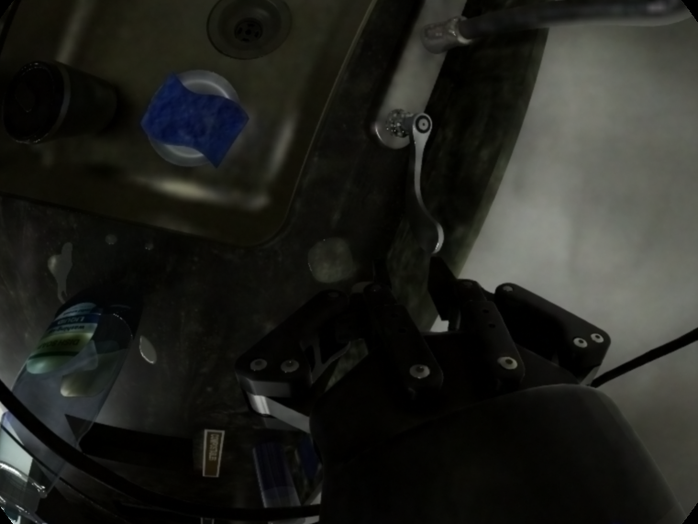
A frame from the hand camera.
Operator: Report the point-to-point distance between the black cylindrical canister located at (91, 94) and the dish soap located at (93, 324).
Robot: About 240 millimetres
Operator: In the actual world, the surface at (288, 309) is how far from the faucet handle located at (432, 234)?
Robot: About 186 millimetres
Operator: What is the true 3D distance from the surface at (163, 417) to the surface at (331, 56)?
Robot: About 546 millimetres
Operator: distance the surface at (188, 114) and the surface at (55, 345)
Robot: About 262 millimetres
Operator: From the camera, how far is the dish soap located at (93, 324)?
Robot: About 168 millimetres
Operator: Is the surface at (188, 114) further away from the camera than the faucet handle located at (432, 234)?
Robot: Yes
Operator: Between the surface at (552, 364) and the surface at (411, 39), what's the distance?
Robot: About 283 millimetres
